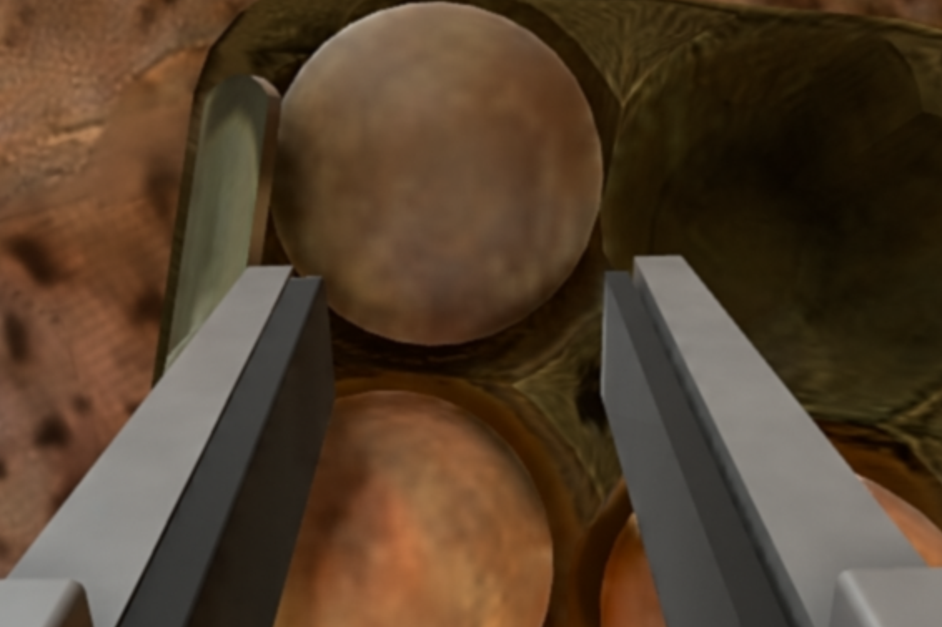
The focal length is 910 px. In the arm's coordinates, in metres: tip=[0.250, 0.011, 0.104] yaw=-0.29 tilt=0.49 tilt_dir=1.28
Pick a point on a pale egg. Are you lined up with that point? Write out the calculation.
Pale egg: at (396, 218)
Going straight down, the gripper lands at: (469, 350)
Gap right in the image ~ -0.007 m
Gap up in the image ~ 0.013 m
Image right, in the arm's axes = (cos(yaw), sin(yaw)) = (cos(-0.29), sin(-0.29)) = (0.958, -0.286)
Image up, in the arm's axes = (-sin(yaw), cos(yaw)) = (0.286, 0.958)
Move = gap right * image right + gap up * image up = -0.007 * (0.958, -0.286) + 0.013 * (0.286, 0.958) = (-0.003, 0.014) m
Goal = tip + move = (0.250, 0.011) + (-0.003, 0.014) = (0.247, 0.025) m
Length of the move = sqrt((-0.003)**2 + 0.014**2) = 0.014 m
Lined up (within 0.02 m)? 0.014 < 0.02, so yes
